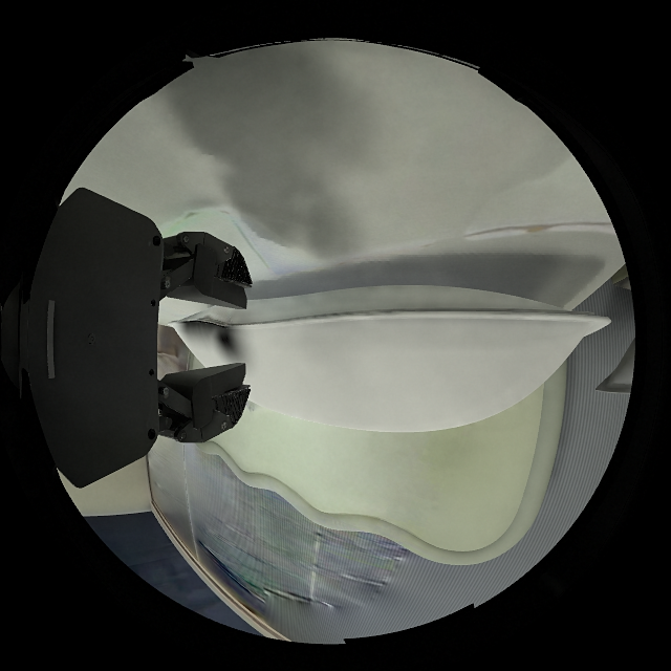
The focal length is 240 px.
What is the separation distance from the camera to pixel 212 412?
122 mm

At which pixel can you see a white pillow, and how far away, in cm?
[312,370], 24.5 cm

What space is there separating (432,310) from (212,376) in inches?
6.04

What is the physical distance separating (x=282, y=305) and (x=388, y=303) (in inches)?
4.95

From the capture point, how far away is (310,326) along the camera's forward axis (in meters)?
0.221

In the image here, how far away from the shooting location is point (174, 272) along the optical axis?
0.090 metres

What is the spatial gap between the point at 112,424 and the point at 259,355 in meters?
0.235

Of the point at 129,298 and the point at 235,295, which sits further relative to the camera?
the point at 235,295

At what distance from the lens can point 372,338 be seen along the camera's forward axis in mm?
193

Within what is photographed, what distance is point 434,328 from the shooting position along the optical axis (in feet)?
0.545

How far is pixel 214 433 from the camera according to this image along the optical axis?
12.2 cm

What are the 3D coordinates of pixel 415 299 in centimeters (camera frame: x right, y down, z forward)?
(6.3, -2.8, 18.0)

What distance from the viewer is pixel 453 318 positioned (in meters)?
0.158

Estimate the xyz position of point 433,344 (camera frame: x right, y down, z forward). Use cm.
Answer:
(7.3, 0.7, 16.9)

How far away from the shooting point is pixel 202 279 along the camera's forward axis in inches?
4.38

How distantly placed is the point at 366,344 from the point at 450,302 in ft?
0.249

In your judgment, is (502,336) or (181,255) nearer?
(181,255)

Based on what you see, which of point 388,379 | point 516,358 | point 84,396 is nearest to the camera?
point 84,396
